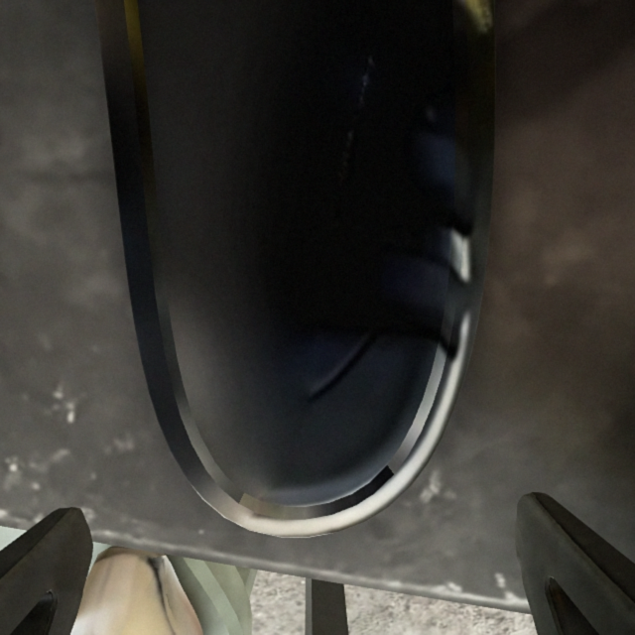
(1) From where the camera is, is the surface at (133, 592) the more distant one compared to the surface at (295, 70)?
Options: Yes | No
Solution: Yes
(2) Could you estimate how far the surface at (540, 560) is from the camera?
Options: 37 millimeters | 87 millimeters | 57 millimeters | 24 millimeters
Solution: 87 millimeters
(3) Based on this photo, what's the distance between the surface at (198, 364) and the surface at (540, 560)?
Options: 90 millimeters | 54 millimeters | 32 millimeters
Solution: 90 millimeters
